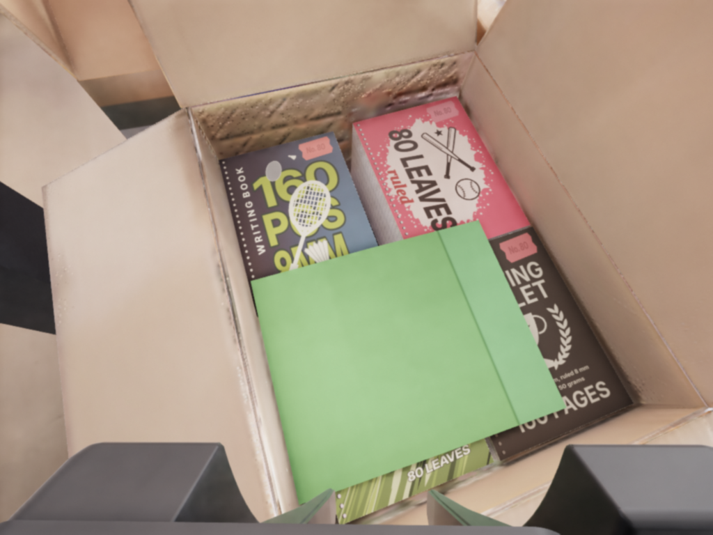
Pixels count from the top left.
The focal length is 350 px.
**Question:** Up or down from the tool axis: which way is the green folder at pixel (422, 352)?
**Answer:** down

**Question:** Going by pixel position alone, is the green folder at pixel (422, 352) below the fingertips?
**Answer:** no

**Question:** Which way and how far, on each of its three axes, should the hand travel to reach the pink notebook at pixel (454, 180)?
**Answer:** right 95 mm / up 101 mm / forward 331 mm

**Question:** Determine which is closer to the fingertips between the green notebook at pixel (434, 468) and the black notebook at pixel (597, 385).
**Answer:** the green notebook

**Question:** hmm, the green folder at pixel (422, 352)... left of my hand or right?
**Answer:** right

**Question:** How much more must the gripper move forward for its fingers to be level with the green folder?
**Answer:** 200 mm

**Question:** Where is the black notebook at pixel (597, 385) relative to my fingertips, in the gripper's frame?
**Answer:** right 219 mm / down 85 mm / forward 196 mm

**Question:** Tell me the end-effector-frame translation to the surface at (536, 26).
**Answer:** right 156 mm / up 249 mm / forward 302 mm

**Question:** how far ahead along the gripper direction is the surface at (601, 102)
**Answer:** 238 mm

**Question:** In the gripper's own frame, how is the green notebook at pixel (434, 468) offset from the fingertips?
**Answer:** right 55 mm / down 135 mm / forward 141 mm

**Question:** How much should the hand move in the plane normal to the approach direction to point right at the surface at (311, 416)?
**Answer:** left 56 mm / down 98 mm

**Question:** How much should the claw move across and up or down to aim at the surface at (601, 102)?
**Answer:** right 196 mm / up 172 mm

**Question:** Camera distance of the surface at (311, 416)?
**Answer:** 322 mm

